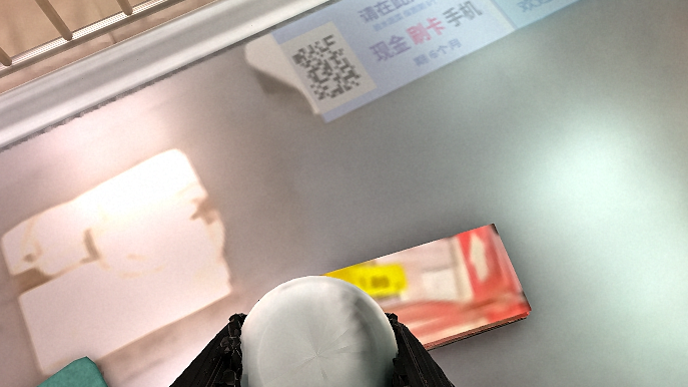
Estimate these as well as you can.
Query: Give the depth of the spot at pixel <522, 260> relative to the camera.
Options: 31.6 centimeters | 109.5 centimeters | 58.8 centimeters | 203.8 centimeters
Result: 31.6 centimeters
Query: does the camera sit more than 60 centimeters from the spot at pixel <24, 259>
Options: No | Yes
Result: No
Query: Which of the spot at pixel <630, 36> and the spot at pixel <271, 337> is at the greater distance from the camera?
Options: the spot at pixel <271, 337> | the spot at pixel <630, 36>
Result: the spot at pixel <630, 36>
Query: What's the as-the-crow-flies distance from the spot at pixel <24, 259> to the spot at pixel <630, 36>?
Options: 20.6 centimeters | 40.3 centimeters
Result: 40.3 centimeters
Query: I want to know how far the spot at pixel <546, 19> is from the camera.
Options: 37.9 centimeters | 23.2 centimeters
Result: 37.9 centimeters
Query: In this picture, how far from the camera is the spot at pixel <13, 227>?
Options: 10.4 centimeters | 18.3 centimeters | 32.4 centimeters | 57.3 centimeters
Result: 32.4 centimeters
